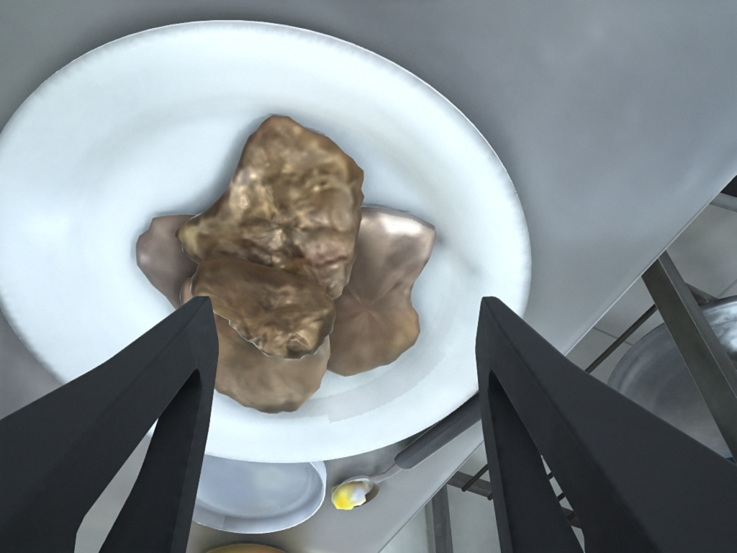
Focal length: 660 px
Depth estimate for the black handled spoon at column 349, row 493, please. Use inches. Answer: 15.7 inches
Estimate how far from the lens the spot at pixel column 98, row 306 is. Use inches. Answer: 12.1 inches
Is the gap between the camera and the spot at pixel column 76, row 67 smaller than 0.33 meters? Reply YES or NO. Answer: YES
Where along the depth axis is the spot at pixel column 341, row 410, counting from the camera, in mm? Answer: 344 millimeters
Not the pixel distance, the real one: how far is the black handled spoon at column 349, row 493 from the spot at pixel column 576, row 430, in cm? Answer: 34.3 centimeters
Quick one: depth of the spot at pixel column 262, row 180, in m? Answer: 0.257 meters
